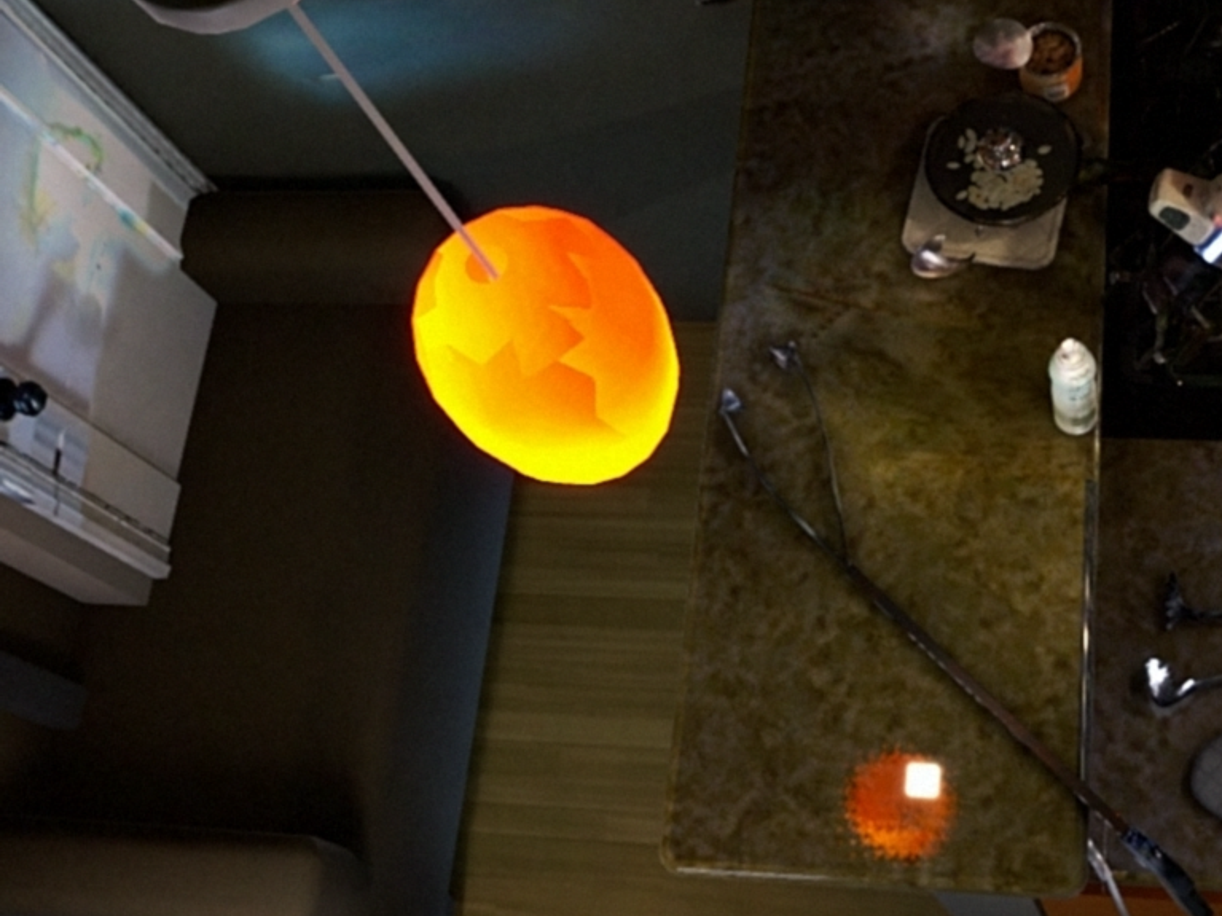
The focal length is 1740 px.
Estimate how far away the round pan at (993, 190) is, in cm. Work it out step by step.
Actual size ≈ 19.2 cm
Opposite edges: (927, 158), (1078, 158)
Size in pixels = 1078 - 927 = 151 px
Depth = focal length × actual size / size in pixels = 1740 × 19.2 / 151 = 221.2 cm
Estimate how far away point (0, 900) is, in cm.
265.5
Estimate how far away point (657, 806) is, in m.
3.151
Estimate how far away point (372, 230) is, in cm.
296.2
